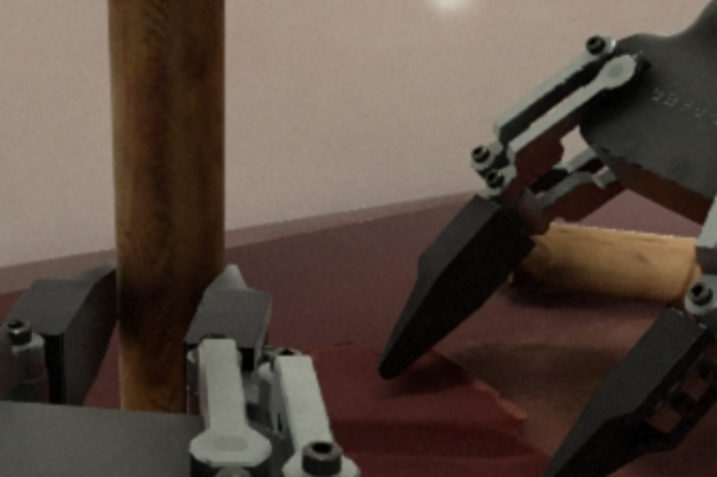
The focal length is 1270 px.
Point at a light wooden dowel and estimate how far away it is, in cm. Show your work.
Position in the image: (189, 111)
Opposite edges: (112, 181), (224, 181)
Apparent span = 224 - 112 = 112 px
Physical span ~ 2.3 cm
Distance from the camera = focal length * physical span / apparent span = 1270 * 2.3 / 112 = 26.1 cm
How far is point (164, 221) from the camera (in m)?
0.255
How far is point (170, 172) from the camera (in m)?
0.251
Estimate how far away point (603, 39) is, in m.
0.361
